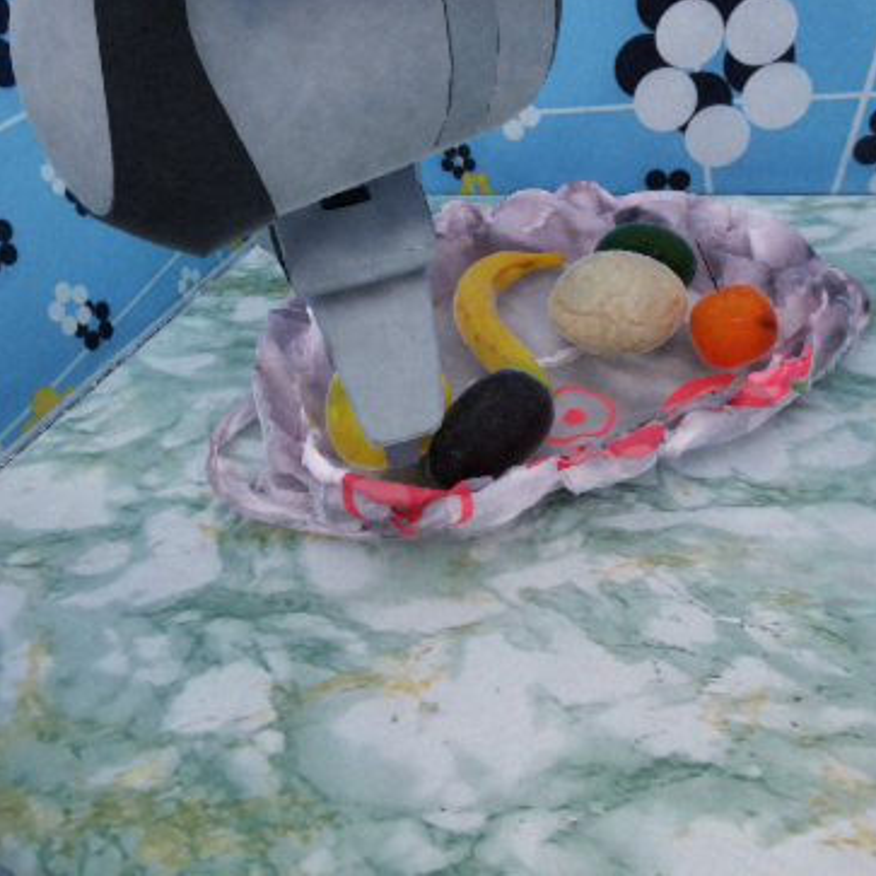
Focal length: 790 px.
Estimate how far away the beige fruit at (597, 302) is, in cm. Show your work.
Actual size ≈ 8.8 cm
Edges: (547, 302), (687, 302)
Size in the image = 687 - 547 = 140 px
Distance from the camera = focal length × actual size / size in the image = 790 × 8.8 / 140 = 49.7 cm
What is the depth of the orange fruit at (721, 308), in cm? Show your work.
Actual size ≈ 4.7 cm
Edges: (694, 344), (743, 282)
Size in the image = √((743 - 694)² + (344 - 282)²) = 79 px
Distance from the camera = focal length × actual size / size in the image = 790 × 4.7 / 79 = 47.0 cm
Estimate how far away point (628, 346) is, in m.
0.504
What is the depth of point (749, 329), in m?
0.466
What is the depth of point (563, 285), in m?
0.518
